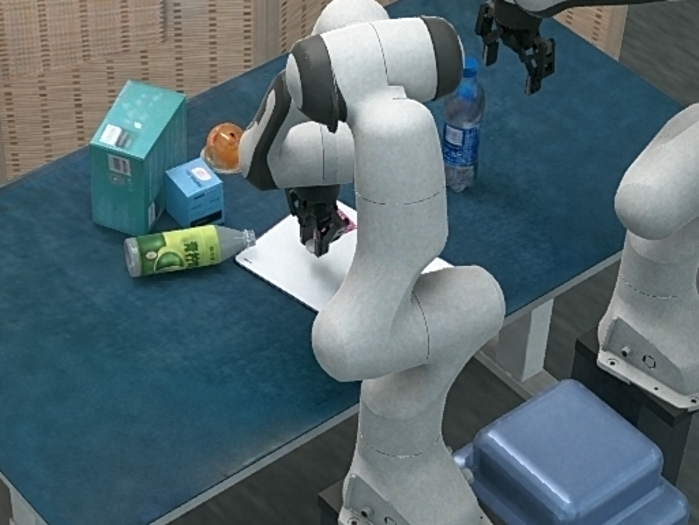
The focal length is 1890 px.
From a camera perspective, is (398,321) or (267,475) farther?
(267,475)

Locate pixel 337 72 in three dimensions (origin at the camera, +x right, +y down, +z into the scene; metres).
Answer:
(-0.015, -0.225, 2.253)

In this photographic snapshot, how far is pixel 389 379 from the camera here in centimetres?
244.5

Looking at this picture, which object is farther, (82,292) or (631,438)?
(82,292)

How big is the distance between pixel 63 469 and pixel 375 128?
2.453 ft

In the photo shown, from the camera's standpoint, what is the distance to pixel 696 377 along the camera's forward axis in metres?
2.751

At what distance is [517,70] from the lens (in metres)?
3.375

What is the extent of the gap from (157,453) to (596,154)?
982mm

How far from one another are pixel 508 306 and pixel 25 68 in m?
1.190

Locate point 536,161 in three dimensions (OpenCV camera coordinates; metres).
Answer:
(0.314, -0.170, 3.189)

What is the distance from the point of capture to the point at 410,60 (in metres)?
2.268

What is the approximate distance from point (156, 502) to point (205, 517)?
0.946 metres

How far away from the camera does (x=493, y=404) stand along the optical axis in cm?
378.8

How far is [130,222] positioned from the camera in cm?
299.4

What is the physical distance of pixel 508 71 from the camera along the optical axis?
3371 millimetres

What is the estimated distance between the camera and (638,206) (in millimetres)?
2546

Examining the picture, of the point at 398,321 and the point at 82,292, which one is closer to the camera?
the point at 398,321

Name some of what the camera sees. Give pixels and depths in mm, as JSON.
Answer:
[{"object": "green box", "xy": [124, 146], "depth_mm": 2915}, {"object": "green-labelled bottle", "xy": [154, 247], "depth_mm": 2907}, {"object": "blue box", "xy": [190, 184], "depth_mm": 2978}]
